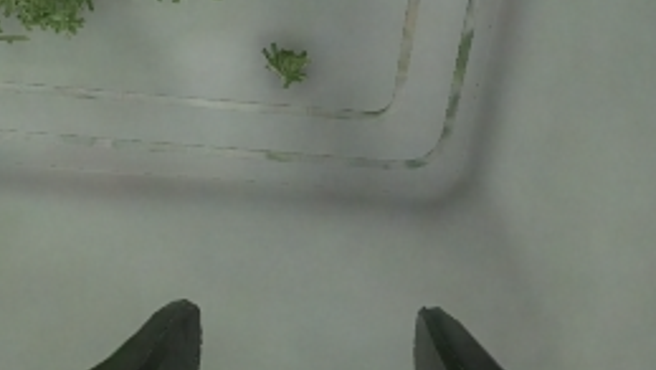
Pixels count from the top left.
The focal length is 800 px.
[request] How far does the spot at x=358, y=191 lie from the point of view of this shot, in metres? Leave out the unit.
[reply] 0.281
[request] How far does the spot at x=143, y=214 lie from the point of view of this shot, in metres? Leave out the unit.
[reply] 0.270
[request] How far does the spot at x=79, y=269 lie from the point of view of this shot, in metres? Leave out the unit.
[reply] 0.246
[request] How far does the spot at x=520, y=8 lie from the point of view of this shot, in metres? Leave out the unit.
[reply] 0.242
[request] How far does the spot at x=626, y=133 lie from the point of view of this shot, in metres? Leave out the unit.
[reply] 0.176
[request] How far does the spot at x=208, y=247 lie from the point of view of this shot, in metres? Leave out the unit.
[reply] 0.259
